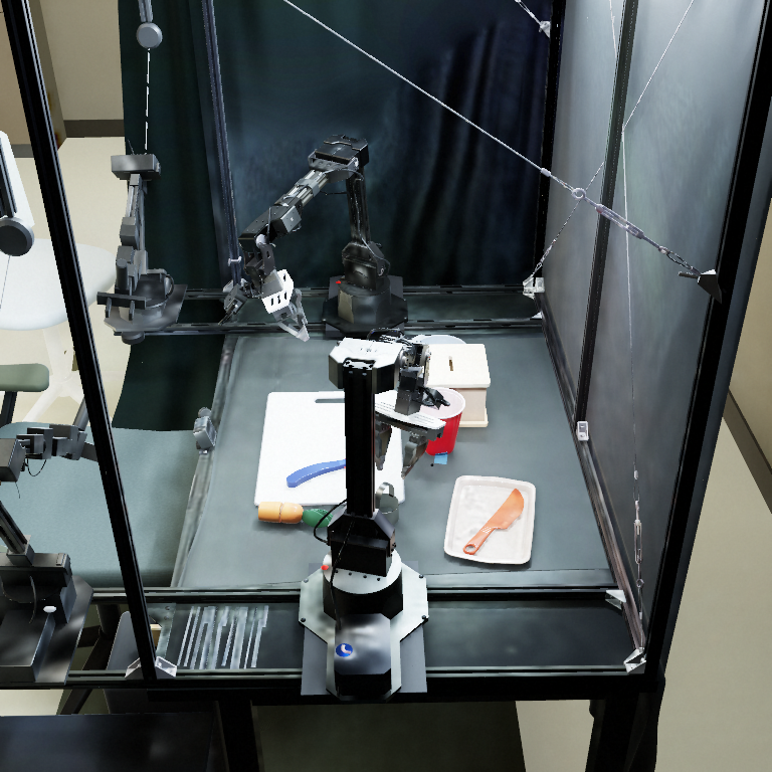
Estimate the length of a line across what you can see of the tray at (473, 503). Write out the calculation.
Actual size ≈ 15.1 cm
Edge pixels: (449, 514), (533, 525)
Apparent size = √((533 - 449)² + (525 - 514)²) = 85 px
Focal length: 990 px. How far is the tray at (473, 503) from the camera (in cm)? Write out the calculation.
Distance from the camera = focal length · actual size / apparent size = 990 · 15.1 / 85 = 175.9 cm
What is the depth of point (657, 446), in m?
1.470
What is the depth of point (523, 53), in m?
2.168
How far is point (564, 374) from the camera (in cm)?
215.1
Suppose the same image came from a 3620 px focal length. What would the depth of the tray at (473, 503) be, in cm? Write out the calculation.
Distance from the camera = focal length · actual size / apparent size = 3620 · 15.1 / 85 = 643.1 cm
